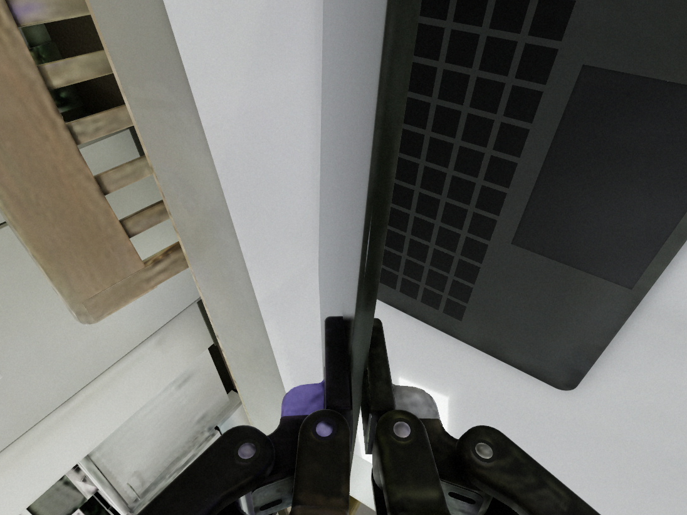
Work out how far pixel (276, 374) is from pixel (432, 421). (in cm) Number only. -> 51.3
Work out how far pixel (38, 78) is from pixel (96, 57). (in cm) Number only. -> 6.8
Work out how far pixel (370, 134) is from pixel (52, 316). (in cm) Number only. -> 189.7
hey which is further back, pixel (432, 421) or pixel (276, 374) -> pixel (276, 374)
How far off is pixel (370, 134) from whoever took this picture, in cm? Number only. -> 8.1
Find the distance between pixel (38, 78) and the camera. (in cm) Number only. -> 44.8
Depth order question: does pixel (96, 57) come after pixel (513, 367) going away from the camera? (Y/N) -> Y
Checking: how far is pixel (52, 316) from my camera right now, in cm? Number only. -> 160.2
